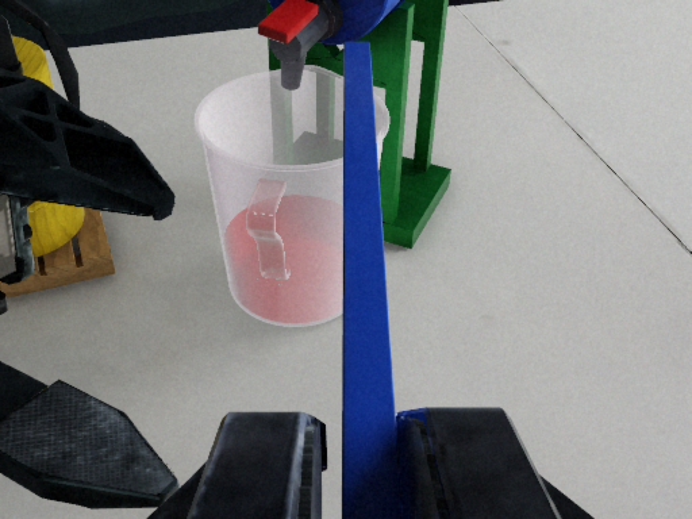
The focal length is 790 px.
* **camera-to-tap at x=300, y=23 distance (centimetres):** 30.2
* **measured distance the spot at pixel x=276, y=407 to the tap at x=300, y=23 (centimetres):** 15.6
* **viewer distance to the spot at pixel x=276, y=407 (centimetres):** 33.3
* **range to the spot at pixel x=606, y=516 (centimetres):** 29.8
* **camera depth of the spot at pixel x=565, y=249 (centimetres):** 41.5
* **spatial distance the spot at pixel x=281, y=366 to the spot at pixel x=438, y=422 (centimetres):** 29.3
